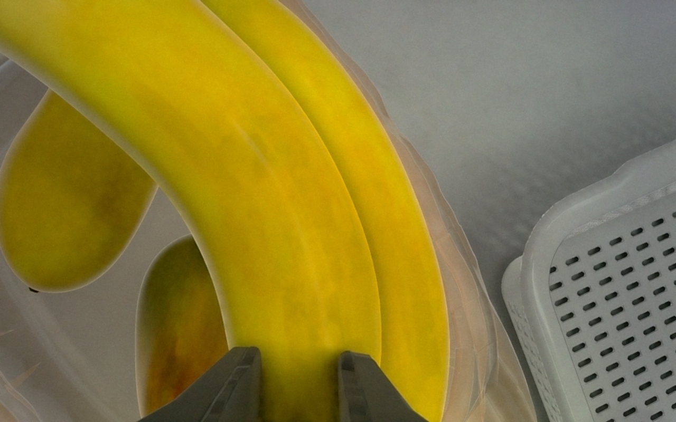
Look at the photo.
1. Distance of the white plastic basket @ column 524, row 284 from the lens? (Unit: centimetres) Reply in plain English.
The white plastic basket @ column 524, row 284 lies at roughly 28.9 centimetres from the camera.
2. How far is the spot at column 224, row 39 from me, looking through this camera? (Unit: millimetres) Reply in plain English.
The camera is separated from the spot at column 224, row 39 by 150 millimetres.
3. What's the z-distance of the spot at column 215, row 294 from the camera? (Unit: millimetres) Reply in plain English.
The camera sees the spot at column 215, row 294 at a depth of 304 millimetres.
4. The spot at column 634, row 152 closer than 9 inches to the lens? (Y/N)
N
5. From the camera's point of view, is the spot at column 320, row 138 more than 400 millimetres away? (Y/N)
N
